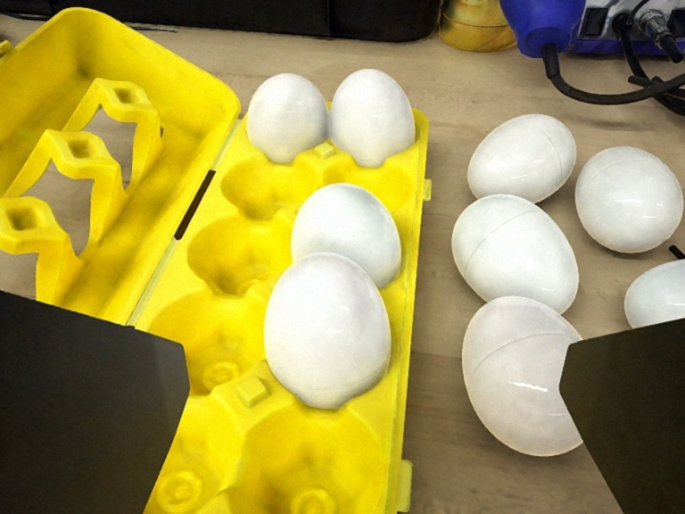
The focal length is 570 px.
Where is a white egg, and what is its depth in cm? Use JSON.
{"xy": [306, 344], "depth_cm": 18.1}
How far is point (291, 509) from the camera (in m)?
0.191
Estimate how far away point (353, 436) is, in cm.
18.9
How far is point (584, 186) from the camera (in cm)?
27.5
